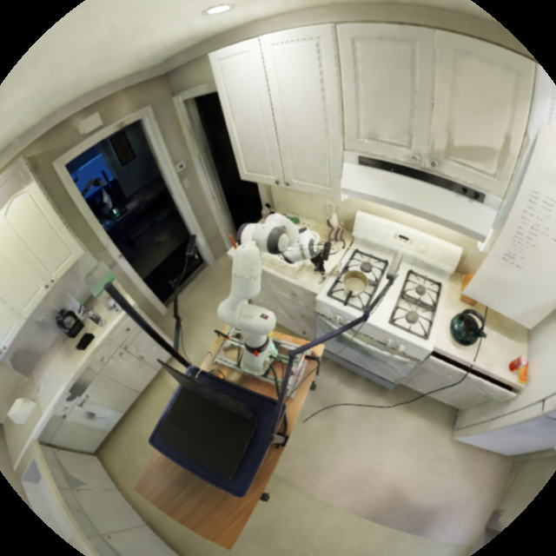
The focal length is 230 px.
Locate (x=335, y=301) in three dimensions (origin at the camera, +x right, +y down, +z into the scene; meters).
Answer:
(0.339, 0.135, 1.337)

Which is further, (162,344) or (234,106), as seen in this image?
(234,106)

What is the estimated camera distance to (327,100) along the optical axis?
800 mm

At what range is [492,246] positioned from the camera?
0.761 m

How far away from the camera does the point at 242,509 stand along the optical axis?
68.1 centimetres

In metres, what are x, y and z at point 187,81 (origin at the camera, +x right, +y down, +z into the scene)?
(-0.768, -1.664, 1.369)

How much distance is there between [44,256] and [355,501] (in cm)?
293.2

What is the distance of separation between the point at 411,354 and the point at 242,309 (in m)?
0.973

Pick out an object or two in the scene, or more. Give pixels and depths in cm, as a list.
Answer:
- dark kettle [461,339]: 94.6 cm
- laptop [225,428]: 77.9 cm
- cabinet door [311,138]: 99.8 cm
- counter drawer [307,314]: 169.0 cm

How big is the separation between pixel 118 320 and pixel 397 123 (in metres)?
2.079

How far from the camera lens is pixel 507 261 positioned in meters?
0.706

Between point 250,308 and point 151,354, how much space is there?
1.572m

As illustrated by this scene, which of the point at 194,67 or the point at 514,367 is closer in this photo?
the point at 514,367

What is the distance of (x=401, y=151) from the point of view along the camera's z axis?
78.7 cm

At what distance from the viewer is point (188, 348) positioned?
7.455 ft

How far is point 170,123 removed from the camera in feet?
5.657

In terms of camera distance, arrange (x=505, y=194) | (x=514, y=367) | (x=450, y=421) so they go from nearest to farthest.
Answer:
(x=505, y=194)
(x=514, y=367)
(x=450, y=421)

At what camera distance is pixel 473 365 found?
35.71 inches
